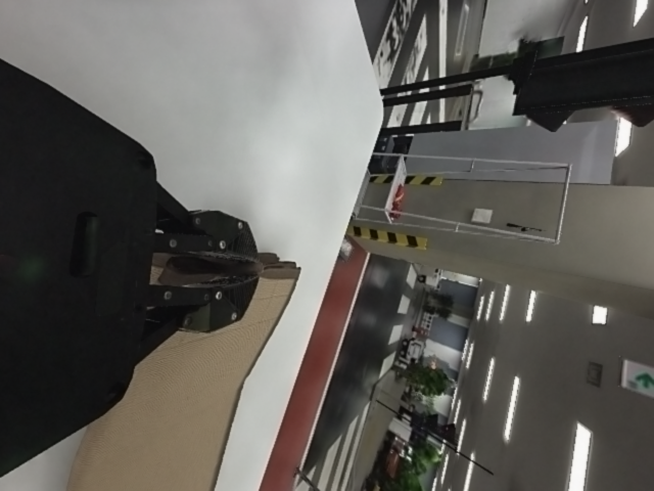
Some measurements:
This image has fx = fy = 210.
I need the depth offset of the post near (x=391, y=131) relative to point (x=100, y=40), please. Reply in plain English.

The camera's distance to the post near (x=391, y=131) is greater than its distance to point (x=100, y=40) by 1.65 meters.

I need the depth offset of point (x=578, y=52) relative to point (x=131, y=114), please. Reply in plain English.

The camera's distance to point (x=578, y=52) is greater than its distance to point (x=131, y=114) by 0.91 meters.

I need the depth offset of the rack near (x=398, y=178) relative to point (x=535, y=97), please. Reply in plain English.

The camera's distance to the rack near (x=398, y=178) is greater than its distance to point (x=535, y=97) by 0.67 meters.

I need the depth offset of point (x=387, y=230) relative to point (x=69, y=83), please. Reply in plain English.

The camera's distance to point (x=387, y=230) is greater than its distance to point (x=69, y=83) by 1.92 meters.

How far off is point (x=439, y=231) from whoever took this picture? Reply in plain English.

The range from the camera to point (x=439, y=231) is 1.85 meters.

